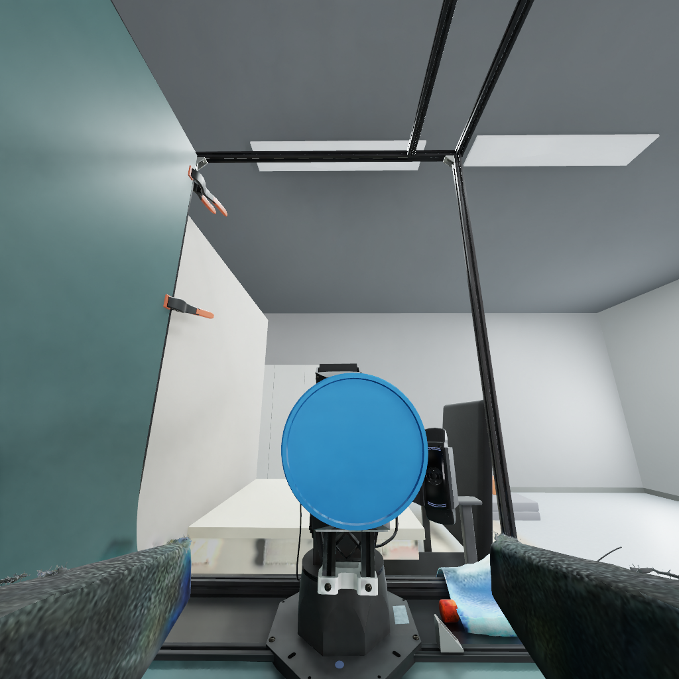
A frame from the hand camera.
distance from the blue cup at [348, 458] to the point at [203, 655] = 46 cm
farther target (the blue cup at [348, 458], the bracket at [451, 642]) = The bracket
estimated depth of the point at [49, 160] = 39 cm
the point at [347, 491] distance from lens = 10 cm
